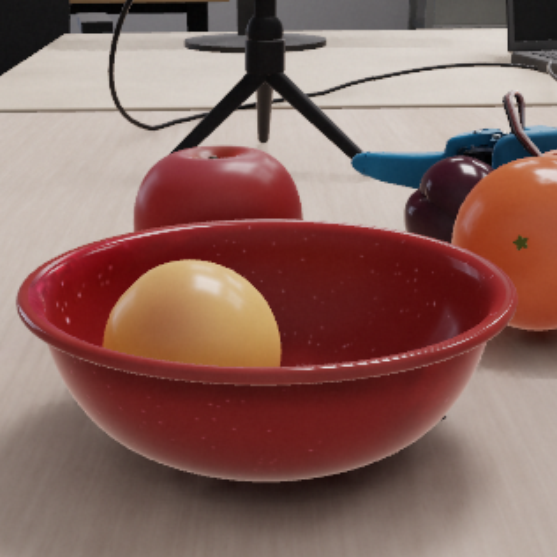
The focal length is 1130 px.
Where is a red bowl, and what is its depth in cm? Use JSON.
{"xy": [411, 337], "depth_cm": 42.1}
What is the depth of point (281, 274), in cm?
45.0
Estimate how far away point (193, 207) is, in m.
0.47
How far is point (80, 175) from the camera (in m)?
0.79
